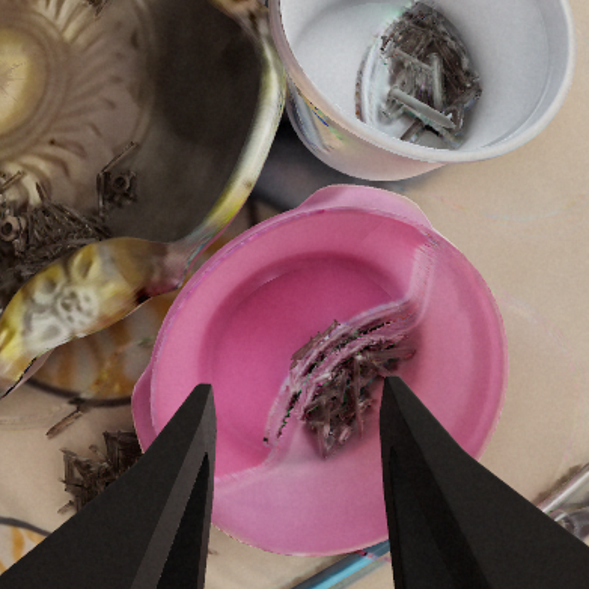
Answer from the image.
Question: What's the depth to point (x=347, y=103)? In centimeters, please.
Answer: approximately 26.2 centimeters

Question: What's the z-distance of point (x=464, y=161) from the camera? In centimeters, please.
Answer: approximately 19.1 centimeters

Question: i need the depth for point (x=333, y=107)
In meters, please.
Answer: approximately 0.187 meters

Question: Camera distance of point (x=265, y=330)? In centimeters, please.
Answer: approximately 26.0 centimeters

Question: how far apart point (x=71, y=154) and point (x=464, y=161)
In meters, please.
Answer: approximately 0.175 meters

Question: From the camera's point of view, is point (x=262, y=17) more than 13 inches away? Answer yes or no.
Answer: no

